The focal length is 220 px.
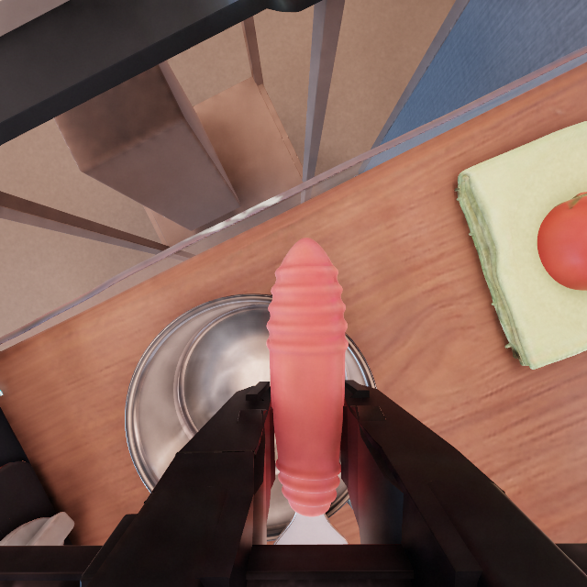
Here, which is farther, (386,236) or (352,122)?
(352,122)

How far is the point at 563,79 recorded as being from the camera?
11.1 centimetres

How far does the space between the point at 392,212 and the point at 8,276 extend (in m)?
1.349

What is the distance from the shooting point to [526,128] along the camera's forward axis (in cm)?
11.2

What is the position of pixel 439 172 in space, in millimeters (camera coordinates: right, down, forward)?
(75, -62, 113)

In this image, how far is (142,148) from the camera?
0.323 m

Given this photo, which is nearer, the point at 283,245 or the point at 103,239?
the point at 283,245

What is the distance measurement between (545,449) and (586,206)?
0.122m

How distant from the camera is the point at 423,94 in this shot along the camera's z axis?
1.432 feet

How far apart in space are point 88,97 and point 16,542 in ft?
0.733

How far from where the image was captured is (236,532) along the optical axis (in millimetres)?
28

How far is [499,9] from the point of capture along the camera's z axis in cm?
28.3

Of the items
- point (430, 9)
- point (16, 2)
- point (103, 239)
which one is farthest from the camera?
point (430, 9)

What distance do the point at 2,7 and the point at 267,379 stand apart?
22.9cm

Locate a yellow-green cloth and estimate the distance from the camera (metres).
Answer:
(502, 229), 0.102 metres

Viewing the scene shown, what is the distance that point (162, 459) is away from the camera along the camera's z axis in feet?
0.308

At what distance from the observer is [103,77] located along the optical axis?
12.1cm

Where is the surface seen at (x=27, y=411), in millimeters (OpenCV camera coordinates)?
(-142, 63, 118)
